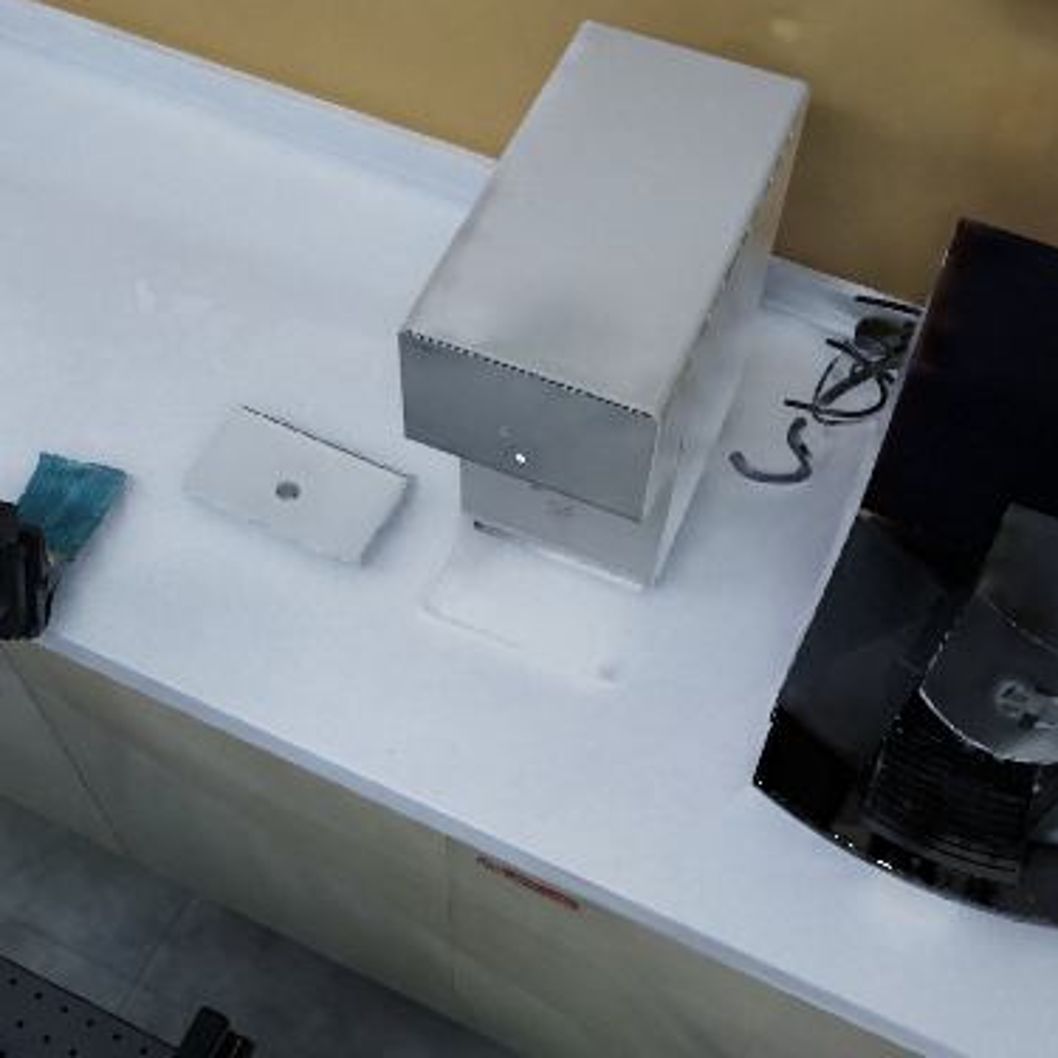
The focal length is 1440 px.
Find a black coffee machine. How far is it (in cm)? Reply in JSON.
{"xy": [1025, 568], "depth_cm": 87.0}
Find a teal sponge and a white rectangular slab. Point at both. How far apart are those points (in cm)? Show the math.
Teal sponge: at (66, 523), depth ≈ 125.0 cm
White rectangular slab: at (306, 506), depth ≈ 125.9 cm
Gap across the image ≈ 20.8 cm
Depth gap = 125.9 - 125.0 = 0.9 cm
Total distance = sqrt(gap across the image^2 + depth gap^2) = sqrt(20.8^2 + 0.9^2) = 20.8 cm
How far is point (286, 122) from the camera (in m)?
1.542
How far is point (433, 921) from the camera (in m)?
1.461
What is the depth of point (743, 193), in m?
0.979
